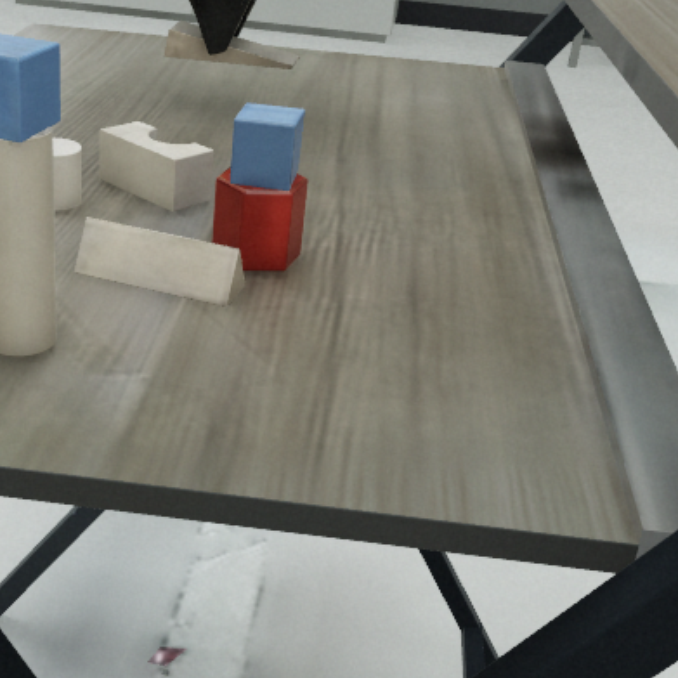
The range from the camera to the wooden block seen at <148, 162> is 54.2 centimeters.
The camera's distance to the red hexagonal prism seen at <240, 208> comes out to 47.5 centimeters.
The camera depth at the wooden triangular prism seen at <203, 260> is 45.7 centimeters.
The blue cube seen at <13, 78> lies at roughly 34.3 centimeters from the camera.
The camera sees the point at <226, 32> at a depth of 69.2 centimeters.
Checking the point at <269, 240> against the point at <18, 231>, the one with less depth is the point at <18, 231>.
